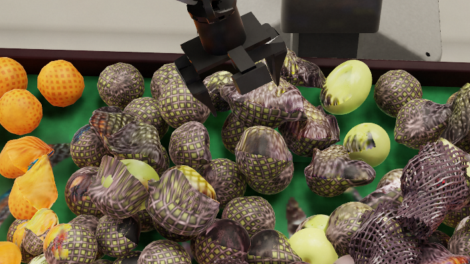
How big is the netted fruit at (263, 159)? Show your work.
Real size ≈ 7.7 cm
Opposite edges: (248, 128), (273, 178)
Size in pixels = √((273 - 248)² + (178 - 128)²) = 56 px
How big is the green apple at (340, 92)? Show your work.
Real size ≈ 8.9 cm
Opposite edges: (324, 109), (367, 66)
Size in pixels = √((367 - 324)² + (109 - 66)²) = 61 px
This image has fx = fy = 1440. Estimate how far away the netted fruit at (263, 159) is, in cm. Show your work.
Distance from the camera = focal length × real size / size in pixels = 1440 × 7.7 / 56 = 198.0 cm
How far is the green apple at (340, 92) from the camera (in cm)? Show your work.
Distance from the camera = focal length × real size / size in pixels = 1440 × 8.9 / 61 = 210.1 cm
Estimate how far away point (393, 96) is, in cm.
212.4
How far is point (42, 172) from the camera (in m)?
2.027
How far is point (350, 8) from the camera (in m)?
2.355
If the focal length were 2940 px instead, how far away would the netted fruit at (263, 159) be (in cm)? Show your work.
Distance from the camera = focal length × real size / size in pixels = 2940 × 7.7 / 56 = 404.2 cm
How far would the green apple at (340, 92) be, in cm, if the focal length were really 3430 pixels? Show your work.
Distance from the camera = focal length × real size / size in pixels = 3430 × 8.9 / 61 = 500.4 cm
